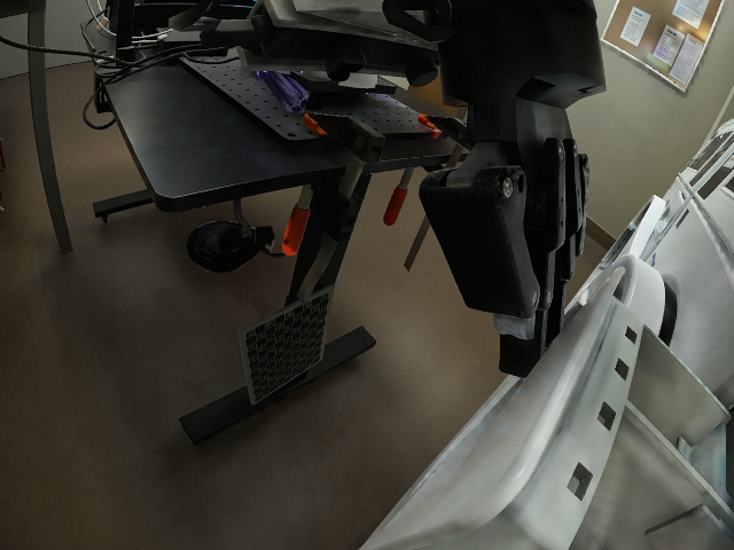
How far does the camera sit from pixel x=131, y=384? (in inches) around 32.4 in
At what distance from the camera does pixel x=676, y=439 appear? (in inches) around 4.3 in
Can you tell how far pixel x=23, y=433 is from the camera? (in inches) around 23.2 in
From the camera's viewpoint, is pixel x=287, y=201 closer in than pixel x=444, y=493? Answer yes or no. no
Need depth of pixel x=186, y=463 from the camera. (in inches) around 28.9 in
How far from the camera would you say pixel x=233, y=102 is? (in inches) around 15.8 in
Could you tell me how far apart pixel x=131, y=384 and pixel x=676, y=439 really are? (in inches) around 42.2 in
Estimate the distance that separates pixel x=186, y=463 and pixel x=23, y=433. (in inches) around 18.5 in
